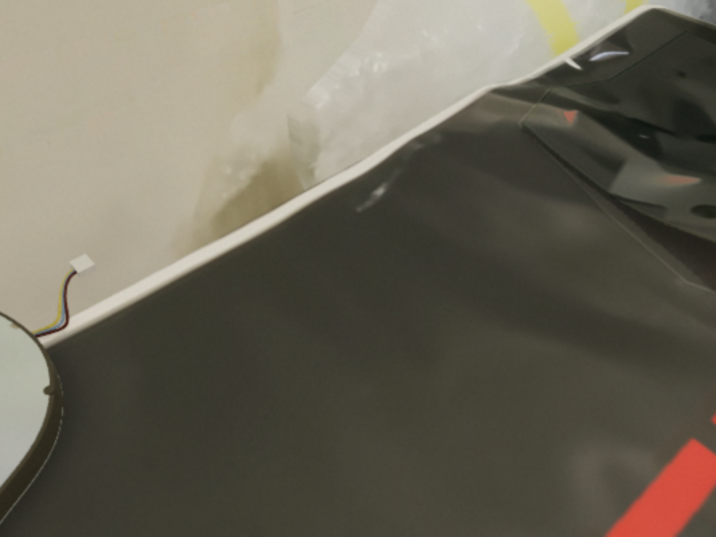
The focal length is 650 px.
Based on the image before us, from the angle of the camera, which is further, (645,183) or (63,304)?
(645,183)

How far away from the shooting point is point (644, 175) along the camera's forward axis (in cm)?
24.8

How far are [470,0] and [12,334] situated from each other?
0.254 metres

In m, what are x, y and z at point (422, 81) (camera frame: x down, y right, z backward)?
(-0.085, 0.029, -0.294)

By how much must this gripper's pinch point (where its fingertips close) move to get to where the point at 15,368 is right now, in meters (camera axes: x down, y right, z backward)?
(0.006, -0.087, -0.089)

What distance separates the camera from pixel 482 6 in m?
0.323

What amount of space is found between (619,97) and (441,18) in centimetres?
8.9

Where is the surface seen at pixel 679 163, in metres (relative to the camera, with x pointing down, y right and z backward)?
(-0.040, 0.121, -0.250)

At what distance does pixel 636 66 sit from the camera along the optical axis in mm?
311

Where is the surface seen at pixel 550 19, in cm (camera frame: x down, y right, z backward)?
(-13.4, 10.3, -35.4)

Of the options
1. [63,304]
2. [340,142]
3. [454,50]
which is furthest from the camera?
[454,50]

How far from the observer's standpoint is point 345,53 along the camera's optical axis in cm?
28.1

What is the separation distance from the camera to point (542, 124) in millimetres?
274

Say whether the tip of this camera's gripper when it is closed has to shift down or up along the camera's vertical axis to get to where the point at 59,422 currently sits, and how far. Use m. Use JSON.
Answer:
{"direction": "down", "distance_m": 0.019}

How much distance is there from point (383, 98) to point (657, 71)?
0.131m

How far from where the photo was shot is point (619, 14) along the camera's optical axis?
390 millimetres

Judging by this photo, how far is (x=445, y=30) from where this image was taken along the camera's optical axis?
30.8 cm

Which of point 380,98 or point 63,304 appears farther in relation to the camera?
point 380,98

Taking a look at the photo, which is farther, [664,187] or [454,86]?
[454,86]

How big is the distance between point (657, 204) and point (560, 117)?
0.211 ft

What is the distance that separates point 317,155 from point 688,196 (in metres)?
0.140

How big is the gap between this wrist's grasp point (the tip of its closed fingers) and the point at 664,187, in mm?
202

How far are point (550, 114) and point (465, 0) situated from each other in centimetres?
7.9

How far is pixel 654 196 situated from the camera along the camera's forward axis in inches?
9.34

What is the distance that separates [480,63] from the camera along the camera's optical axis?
0.324 metres

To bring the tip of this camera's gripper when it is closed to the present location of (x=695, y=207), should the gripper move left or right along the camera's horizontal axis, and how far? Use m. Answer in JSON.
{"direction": "right", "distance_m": 0.122}

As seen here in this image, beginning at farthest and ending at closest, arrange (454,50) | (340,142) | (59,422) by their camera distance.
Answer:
1. (454,50)
2. (340,142)
3. (59,422)
